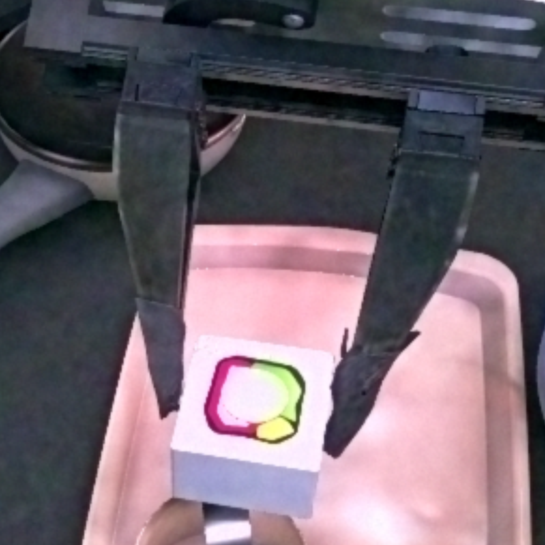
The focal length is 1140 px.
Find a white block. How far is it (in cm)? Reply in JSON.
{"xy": [246, 418], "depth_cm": 28.4}
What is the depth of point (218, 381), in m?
0.293
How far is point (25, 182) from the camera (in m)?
0.477
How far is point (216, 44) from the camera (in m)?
0.294
